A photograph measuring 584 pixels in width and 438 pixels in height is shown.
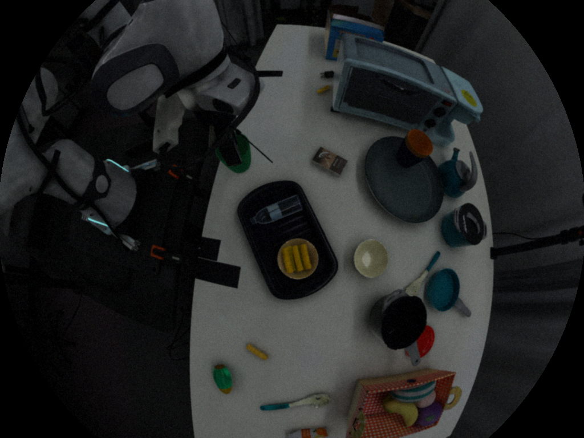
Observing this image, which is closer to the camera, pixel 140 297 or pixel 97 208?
pixel 97 208

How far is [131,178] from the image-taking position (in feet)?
1.27

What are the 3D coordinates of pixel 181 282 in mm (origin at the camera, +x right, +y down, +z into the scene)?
(-722, 413, 1149)

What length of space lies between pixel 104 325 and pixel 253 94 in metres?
2.03

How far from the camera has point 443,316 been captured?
15.76 inches

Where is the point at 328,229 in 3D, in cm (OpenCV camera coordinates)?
(8.4, 2.4, 45.7)

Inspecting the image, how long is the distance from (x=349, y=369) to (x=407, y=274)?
271mm

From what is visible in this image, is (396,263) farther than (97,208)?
Yes

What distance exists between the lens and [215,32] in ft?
0.48

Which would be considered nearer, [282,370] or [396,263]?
[282,370]

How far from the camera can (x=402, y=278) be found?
1.409 ft

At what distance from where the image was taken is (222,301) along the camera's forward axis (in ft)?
1.35

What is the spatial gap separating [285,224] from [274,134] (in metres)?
0.25

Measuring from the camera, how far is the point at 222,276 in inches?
16.77

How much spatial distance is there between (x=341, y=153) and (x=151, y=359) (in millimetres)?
1745

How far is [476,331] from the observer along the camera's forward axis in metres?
0.38

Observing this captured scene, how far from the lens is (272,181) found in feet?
1.59
